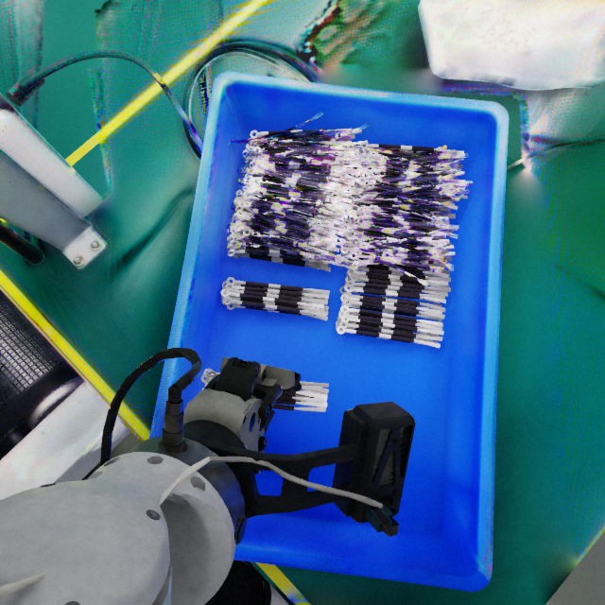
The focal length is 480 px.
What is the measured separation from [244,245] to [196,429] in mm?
233

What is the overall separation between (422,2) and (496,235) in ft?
0.99

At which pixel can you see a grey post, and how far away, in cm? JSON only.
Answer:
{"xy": [45, 178], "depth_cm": 40.5}

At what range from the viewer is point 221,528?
0.709 ft

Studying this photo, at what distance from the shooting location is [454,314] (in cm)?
48.5

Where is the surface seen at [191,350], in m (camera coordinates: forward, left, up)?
(0.285, 0.066, -0.029)

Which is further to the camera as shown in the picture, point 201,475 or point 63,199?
point 63,199

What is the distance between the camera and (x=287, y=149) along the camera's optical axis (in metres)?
0.49

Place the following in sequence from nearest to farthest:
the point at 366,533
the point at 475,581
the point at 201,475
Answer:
1. the point at 201,475
2. the point at 475,581
3. the point at 366,533

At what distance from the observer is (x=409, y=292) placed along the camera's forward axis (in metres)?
0.49

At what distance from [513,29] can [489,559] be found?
0.51 meters

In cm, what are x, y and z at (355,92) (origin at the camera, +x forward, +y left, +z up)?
(46.5, -5.2, 20.5)

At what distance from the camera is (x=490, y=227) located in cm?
44.3

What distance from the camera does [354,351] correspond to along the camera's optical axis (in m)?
0.48

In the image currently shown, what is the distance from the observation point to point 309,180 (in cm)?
47.4

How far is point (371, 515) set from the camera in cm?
27.5

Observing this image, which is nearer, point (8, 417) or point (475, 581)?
point (475, 581)

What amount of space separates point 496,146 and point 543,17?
0.17 m
